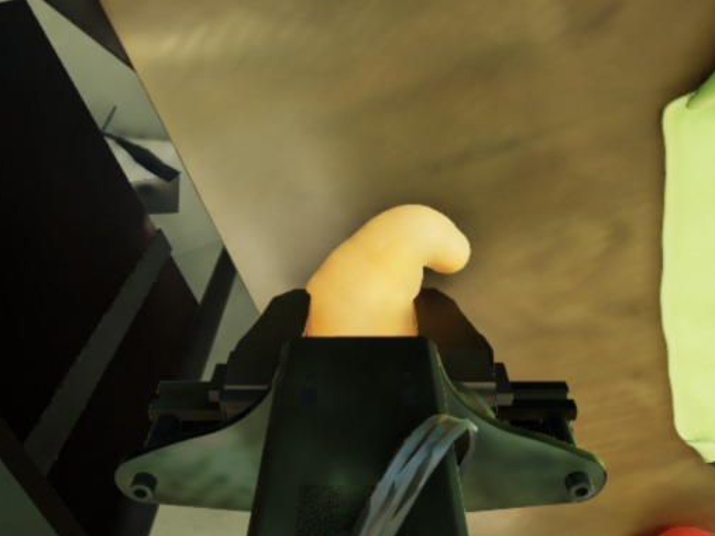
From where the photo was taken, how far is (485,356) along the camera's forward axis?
0.483ft

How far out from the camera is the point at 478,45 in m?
0.164

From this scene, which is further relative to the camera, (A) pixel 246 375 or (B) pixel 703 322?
(B) pixel 703 322

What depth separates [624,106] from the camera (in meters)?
0.172

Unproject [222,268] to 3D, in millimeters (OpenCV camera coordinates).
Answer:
(-180, 1, 846)

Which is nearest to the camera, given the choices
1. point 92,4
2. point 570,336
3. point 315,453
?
point 315,453

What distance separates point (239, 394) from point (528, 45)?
11.4cm

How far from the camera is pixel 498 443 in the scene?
127 mm

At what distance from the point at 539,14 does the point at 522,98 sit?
0.021 m

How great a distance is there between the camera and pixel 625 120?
174 millimetres

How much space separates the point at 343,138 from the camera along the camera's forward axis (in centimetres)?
17.6

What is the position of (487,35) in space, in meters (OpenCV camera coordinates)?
(0.034, -0.060, 0.163)

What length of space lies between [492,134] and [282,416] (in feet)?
0.360

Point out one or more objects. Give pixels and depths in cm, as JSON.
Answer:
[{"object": "toy croissant", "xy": [380, 263], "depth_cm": 17.0}]

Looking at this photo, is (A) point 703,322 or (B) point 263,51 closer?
(B) point 263,51

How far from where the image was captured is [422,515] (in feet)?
0.268

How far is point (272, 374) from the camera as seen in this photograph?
0.468 feet
